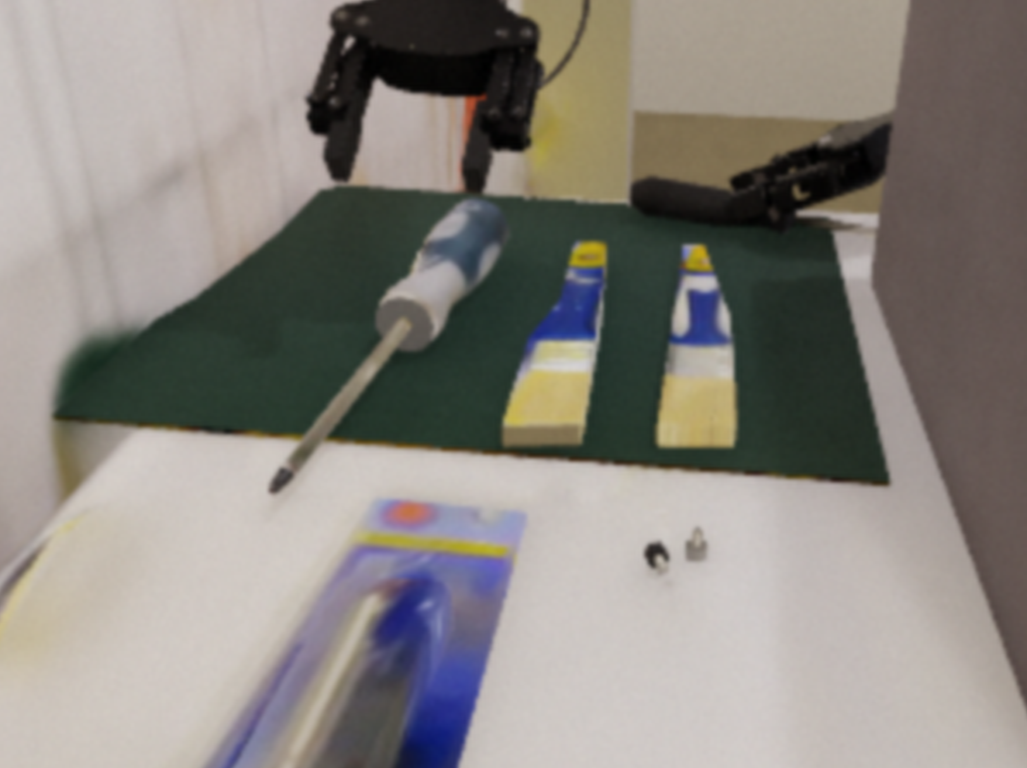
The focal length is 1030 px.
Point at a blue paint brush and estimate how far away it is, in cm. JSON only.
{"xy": [539, 404], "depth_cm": 39.0}
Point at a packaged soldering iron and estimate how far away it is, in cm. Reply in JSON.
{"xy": [353, 687], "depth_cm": 24.6}
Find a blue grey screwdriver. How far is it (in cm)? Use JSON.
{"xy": [480, 229], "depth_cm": 49.9}
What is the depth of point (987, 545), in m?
0.318
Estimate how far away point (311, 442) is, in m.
0.355
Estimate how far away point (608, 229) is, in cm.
59.4
